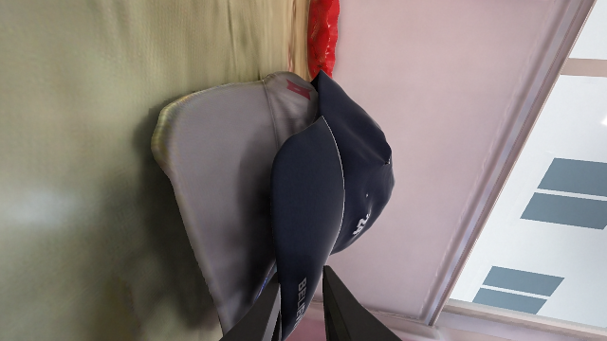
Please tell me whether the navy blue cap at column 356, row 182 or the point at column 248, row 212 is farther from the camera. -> the navy blue cap at column 356, row 182
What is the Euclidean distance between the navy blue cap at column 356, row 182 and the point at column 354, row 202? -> 0.6 inches
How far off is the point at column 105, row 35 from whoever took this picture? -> 2.7 inches
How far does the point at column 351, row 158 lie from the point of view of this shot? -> 6.4 inches
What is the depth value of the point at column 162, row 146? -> 3.1 inches
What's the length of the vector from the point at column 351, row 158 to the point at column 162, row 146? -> 4.7 inches
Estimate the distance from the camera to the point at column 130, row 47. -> 3.0 inches
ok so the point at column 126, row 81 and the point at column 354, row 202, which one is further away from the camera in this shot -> the point at column 354, row 202
